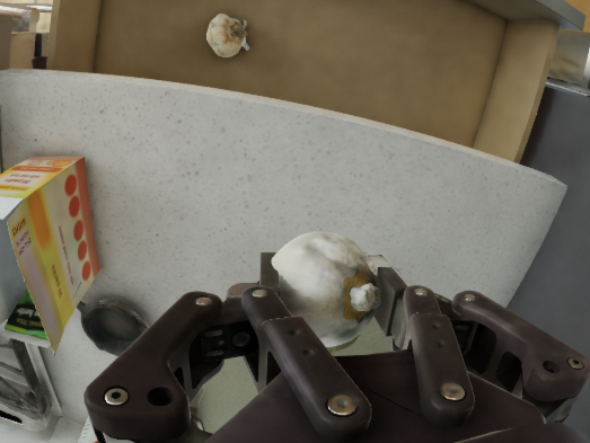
Does point column 429, row 249 or the cardboard box at column 24, row 228 sit farther from the camera?
a: point column 429, row 249
b: the cardboard box at column 24, row 228
a: point column 429, row 249
Does point column 93, row 53 or point column 456, row 302 sit farther from the camera?
a: point column 456, row 302
b: point column 93, row 53
b: point column 93, row 53
Does point column 517, row 176 or point column 170, row 98 sit farther from the camera?
a: point column 170, row 98
b: point column 517, row 176
b: point column 517, row 176
Does point column 217, row 301 or the garlic bulb at column 221, row 36 sit farther from the camera?
a: the garlic bulb at column 221, row 36
b: point column 217, row 301
a: the garlic bulb at column 221, row 36
What distance is there between the garlic bulb at column 221, row 36 and the cardboard box at column 24, row 228?
a: 0.147 meters
b: 0.316 meters
c: 0.068 meters
d: 0.679 meters
b: 0.316 meters
